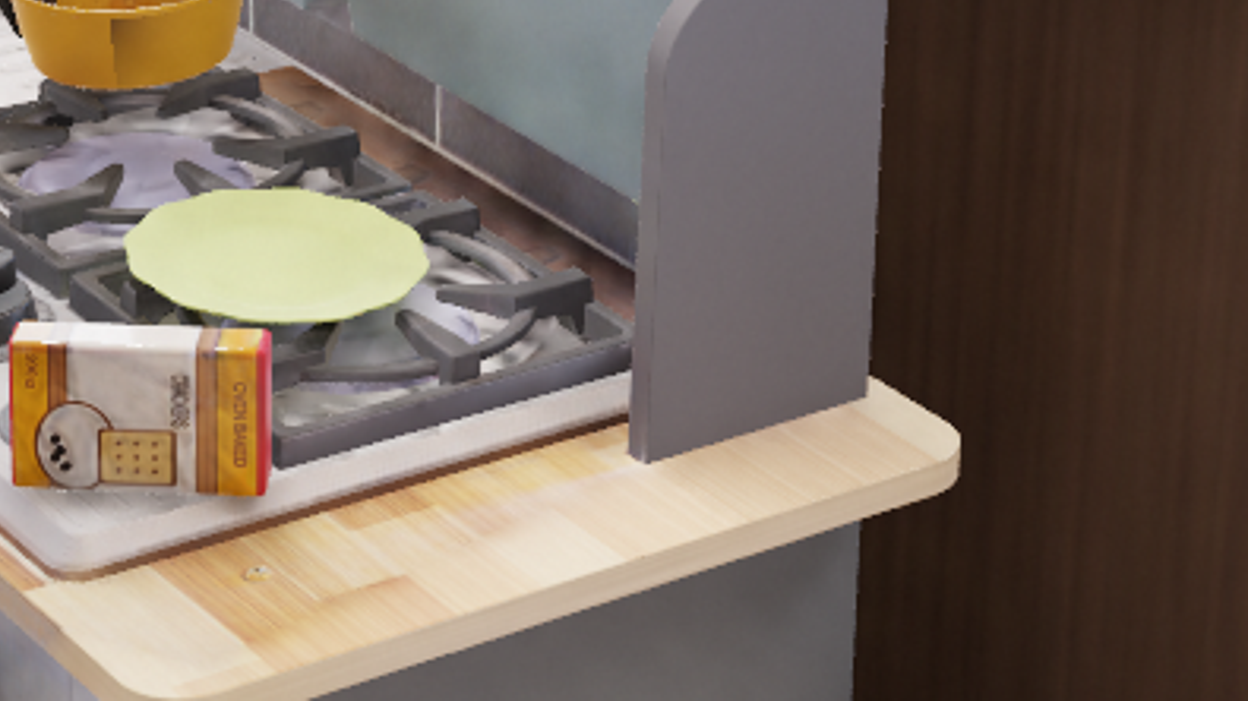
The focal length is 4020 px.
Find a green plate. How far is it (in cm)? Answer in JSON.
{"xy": [289, 254], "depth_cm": 127.8}
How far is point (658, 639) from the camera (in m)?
1.249
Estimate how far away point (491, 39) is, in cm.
134.5
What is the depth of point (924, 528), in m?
1.493
